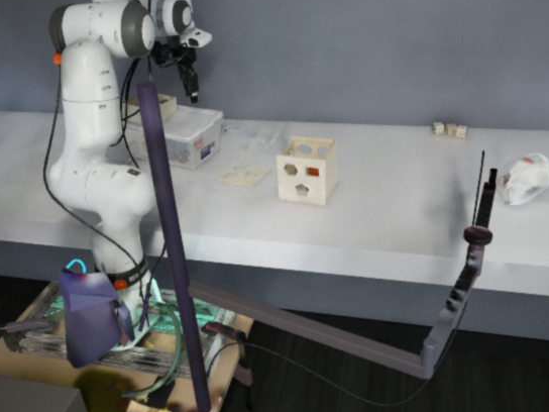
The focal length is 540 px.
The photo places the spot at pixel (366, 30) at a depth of 1.81 metres.
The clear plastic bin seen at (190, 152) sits 1.73 metres from the camera.
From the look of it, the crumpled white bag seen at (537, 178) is 1.41 metres from the camera.
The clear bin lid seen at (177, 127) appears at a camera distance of 1.78 metres.
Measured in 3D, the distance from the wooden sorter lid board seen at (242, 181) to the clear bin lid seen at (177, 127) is 0.31 metres.
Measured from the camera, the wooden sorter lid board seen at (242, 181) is 1.67 metres away.
